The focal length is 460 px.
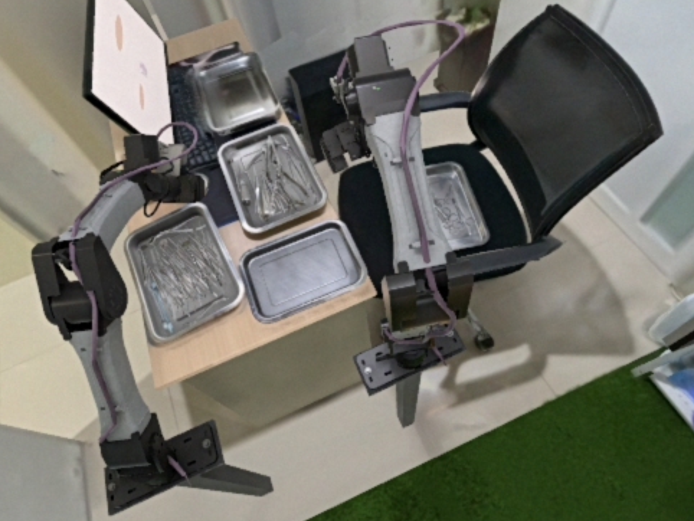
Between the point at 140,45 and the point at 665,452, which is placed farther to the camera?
the point at 665,452

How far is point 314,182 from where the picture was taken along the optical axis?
1130 mm

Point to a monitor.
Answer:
(127,98)

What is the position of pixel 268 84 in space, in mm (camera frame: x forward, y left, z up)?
(1275, 228, 515)

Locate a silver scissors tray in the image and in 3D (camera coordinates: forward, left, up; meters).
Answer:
[464, 239], at (1.292, -0.332, 0.065)

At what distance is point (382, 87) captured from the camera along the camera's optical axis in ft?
1.67

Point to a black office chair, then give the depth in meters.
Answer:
(553,131), 1.082 meters

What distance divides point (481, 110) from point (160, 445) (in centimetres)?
114.7

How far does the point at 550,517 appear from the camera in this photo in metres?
1.43

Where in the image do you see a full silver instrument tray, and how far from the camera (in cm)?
[130, 241], 108.9 cm

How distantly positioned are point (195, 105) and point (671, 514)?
1.82 meters

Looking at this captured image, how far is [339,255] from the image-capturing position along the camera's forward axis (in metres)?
1.04

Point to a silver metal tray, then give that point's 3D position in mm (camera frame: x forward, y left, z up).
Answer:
[331,254], at (1041, 35, 19)

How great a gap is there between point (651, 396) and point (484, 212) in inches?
33.71

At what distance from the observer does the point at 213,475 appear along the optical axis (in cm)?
104.1

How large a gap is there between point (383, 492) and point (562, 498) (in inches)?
21.00

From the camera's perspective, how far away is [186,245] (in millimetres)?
1070

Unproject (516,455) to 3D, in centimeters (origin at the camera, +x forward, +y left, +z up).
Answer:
(150.6, -53.3, -60.7)

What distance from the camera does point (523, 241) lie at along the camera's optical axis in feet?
4.25

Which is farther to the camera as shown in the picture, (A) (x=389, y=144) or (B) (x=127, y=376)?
(B) (x=127, y=376)

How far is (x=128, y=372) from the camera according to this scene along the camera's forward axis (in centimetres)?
73.4

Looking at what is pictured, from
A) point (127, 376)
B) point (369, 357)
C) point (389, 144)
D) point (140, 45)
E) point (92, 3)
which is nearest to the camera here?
point (389, 144)
